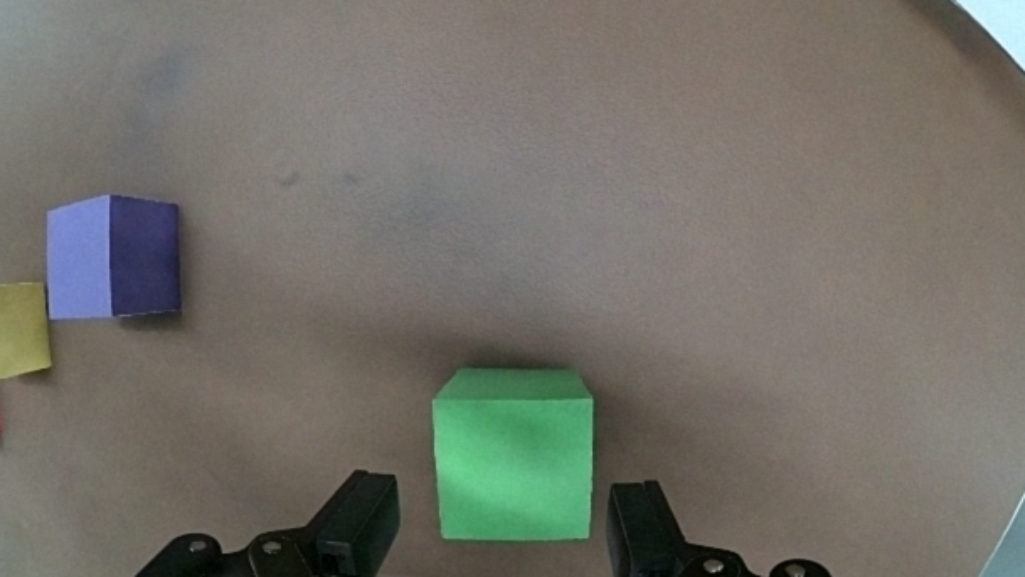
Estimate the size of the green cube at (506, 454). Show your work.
True size ≈ 6.0 cm
Opposite edges: (434, 454), (592, 454)
Apparent size = 592 - 434 = 158 px
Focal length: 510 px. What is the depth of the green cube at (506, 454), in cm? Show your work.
Distance = focal length · true size / apparent size = 510 · 6.0 / 158 = 19.4 cm
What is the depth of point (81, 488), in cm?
25.7
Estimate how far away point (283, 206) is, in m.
0.240
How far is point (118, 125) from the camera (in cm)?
23.6
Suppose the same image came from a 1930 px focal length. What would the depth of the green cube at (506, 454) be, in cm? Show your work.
Distance = focal length · true size / apparent size = 1930 · 6.0 / 158 = 73.3 cm
